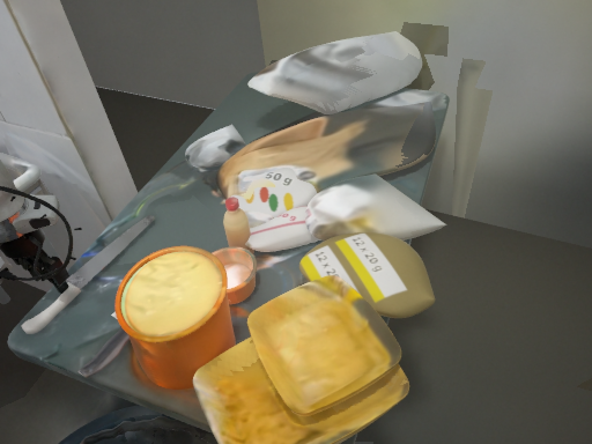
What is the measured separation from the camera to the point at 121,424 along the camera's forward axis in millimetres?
950

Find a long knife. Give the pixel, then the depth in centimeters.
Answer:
(29, 328), 95.4 centimeters

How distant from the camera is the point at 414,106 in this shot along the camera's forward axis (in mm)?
1376

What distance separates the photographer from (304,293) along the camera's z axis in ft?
2.86

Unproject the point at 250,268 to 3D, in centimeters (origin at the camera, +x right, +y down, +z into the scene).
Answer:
(-9.9, 10.2, 102.0)

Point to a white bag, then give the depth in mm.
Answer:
(326,221), 1031 mm

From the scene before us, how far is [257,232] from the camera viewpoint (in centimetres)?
104.8

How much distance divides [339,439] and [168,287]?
366 millimetres

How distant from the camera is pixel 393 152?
3.989ft

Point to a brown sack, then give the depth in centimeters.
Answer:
(389, 149), 122.1 centimeters

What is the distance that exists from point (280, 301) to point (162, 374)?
23.8cm

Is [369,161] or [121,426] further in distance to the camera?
[369,161]

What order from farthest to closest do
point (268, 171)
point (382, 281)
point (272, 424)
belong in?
1. point (268, 171)
2. point (382, 281)
3. point (272, 424)

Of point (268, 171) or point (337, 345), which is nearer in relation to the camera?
point (337, 345)

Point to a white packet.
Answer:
[288, 226]

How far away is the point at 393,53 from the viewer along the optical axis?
1434mm

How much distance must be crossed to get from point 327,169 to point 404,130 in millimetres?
267

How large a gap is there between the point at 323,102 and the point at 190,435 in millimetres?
956

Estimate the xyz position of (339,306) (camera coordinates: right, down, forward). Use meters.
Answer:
(0.080, 0.157, 0.865)

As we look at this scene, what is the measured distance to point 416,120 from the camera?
51.83 inches

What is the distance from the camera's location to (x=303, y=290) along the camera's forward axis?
871mm

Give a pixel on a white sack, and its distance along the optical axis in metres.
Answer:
(323,81), 1.344 metres
